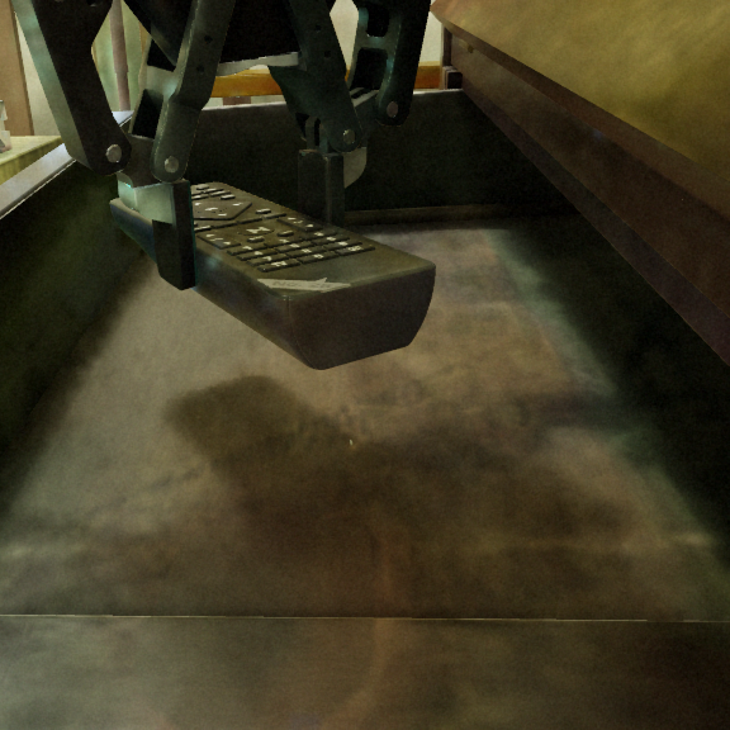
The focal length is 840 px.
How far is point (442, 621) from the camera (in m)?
0.226
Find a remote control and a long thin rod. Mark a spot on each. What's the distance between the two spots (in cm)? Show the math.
Remote control: at (306, 304), depth ≈ 23.5 cm
Long thin rod: at (114, 17), depth ≈ 102.2 cm
Offset across the image ≈ 44.2 cm
Depth offset = 102.2 − 23.5 = 78.7 cm
Distance = √(offset across the image² + depth offset²) = √(44.2² + 78.7²) = 90.3 cm
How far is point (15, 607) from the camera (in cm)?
25.6
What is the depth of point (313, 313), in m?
0.237
